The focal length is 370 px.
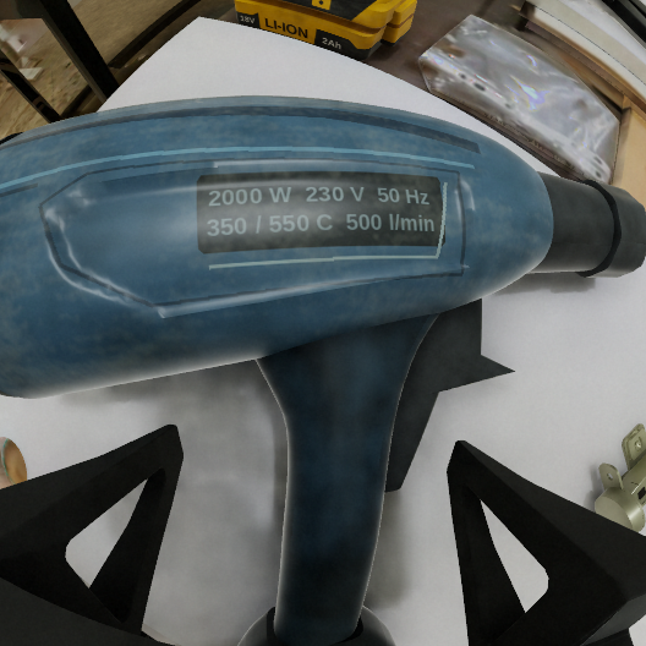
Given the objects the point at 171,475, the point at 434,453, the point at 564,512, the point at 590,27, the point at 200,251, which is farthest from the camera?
the point at 590,27

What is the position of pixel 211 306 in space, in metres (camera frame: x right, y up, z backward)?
(-0.025, 0.004, -0.079)

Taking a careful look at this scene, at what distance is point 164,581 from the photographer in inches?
5.38

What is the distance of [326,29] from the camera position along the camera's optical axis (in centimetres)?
19.2

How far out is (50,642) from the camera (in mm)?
24

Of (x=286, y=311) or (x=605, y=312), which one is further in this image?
(x=605, y=312)

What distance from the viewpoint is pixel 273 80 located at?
0.586 ft

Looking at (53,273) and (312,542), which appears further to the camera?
(312,542)

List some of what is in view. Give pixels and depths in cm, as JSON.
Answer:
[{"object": "clear plastic bag", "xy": [581, 136], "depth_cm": 20.3}, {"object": "metal hinge", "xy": [614, 505], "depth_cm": 12.4}]

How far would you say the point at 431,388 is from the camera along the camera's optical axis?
118 mm

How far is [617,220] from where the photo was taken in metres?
0.12

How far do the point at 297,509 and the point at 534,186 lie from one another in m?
0.13

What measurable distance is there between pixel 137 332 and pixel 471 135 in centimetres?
10.9

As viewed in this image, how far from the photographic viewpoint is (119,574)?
73mm

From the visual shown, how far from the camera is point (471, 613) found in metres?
0.07

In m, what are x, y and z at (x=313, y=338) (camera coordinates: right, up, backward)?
(-0.002, -0.004, -0.099)

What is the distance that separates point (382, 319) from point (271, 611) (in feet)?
0.44

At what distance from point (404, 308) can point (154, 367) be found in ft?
0.23
